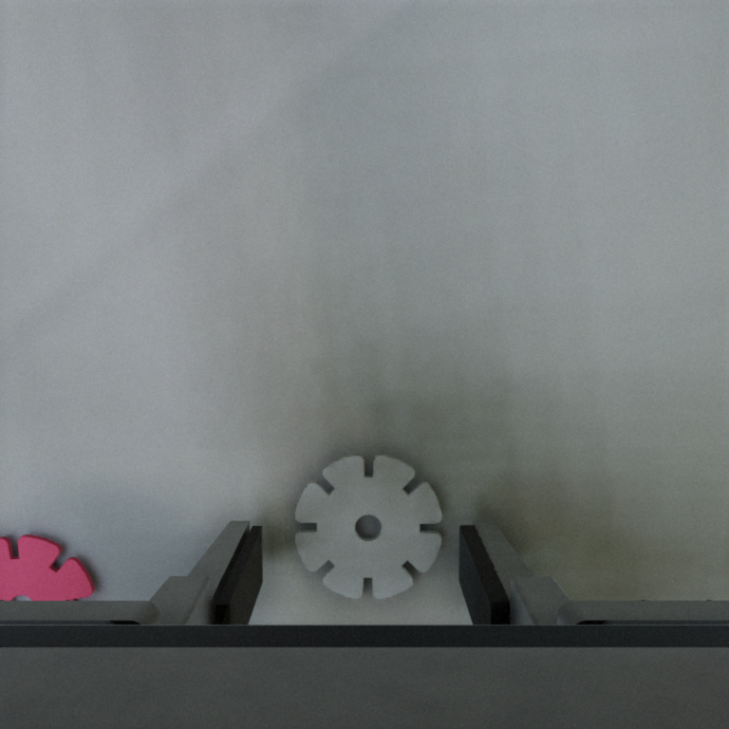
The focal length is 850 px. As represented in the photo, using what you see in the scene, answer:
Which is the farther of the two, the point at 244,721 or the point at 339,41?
the point at 339,41

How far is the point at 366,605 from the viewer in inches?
7.51

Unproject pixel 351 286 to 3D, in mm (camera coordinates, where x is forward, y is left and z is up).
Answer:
(184, 3, 17)

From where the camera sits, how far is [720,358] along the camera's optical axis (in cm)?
18.5

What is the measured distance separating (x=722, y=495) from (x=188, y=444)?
11.8 centimetres

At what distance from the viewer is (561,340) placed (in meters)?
0.185

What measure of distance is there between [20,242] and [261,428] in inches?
2.58

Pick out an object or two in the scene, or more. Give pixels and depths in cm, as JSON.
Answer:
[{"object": "white snowflake block", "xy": [363, 558], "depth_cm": 18.7}]

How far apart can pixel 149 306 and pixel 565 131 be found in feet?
0.316

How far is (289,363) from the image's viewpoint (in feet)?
0.608

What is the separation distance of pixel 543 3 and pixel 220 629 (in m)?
0.147

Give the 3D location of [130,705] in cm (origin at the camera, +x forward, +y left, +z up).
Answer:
(6.9, 1.9, -2.8)

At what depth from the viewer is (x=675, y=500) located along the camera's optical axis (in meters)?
0.188

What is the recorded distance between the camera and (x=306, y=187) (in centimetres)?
18.1

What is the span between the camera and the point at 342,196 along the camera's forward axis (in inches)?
7.15

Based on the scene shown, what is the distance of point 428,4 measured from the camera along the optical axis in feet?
0.582

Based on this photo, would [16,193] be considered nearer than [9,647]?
No

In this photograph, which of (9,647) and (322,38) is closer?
(9,647)
